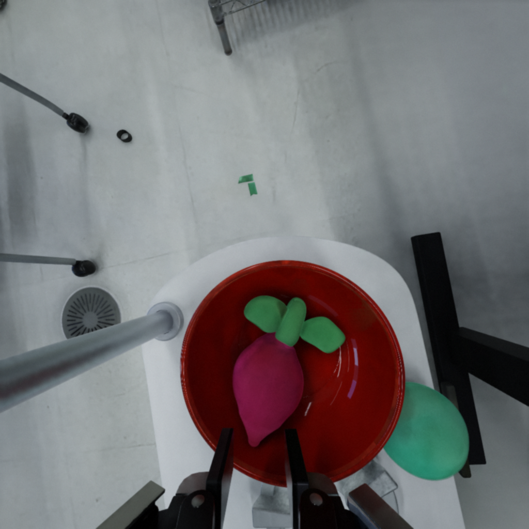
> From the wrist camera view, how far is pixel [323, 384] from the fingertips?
Looks like 0.089m.
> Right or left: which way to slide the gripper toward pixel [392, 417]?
I'm going with right.
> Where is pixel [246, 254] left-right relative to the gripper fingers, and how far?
Just about 0.017m to the left.
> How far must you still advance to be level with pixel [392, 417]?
Close to 0.017m.
